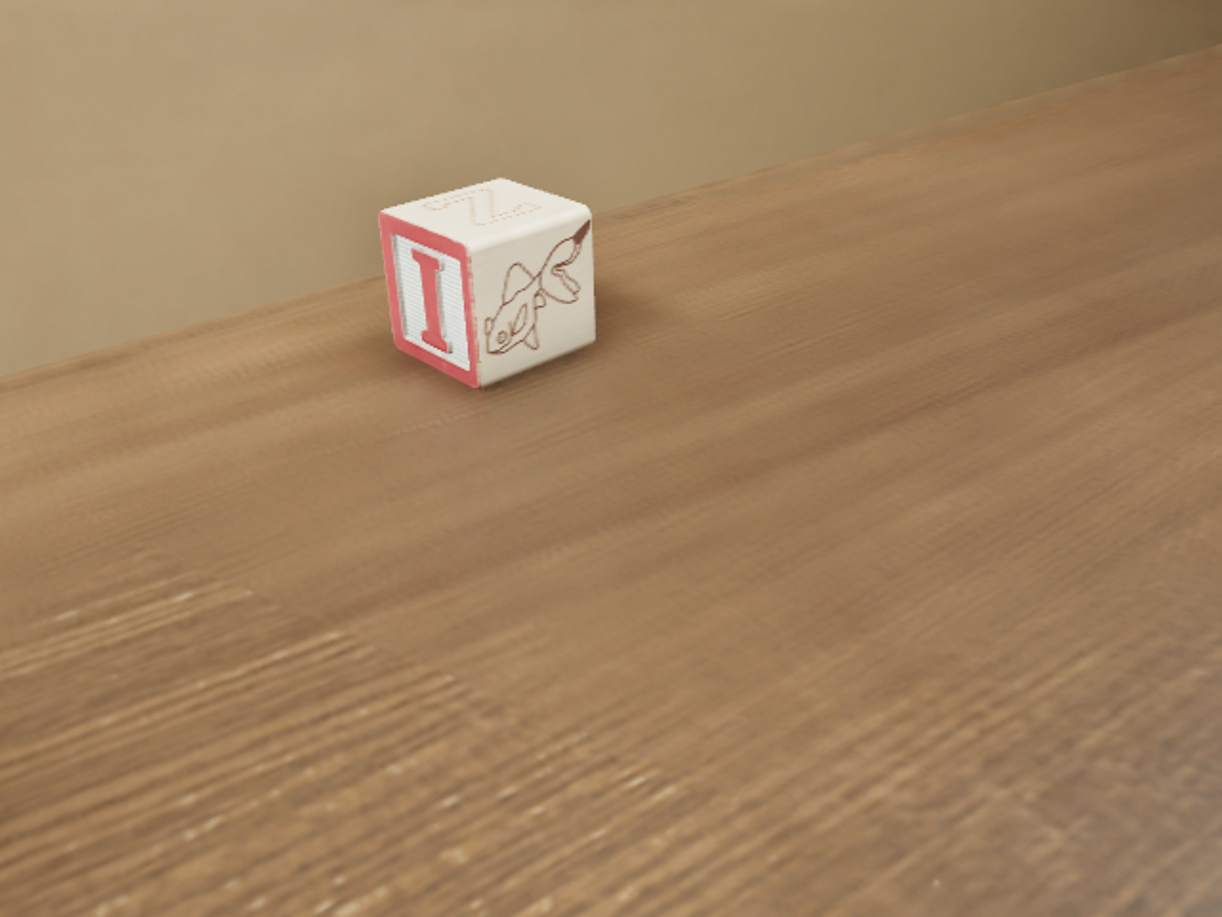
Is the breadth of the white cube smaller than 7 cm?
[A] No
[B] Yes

[B] Yes

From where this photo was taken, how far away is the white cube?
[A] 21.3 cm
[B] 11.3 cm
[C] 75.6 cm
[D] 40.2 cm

[A] 21.3 cm

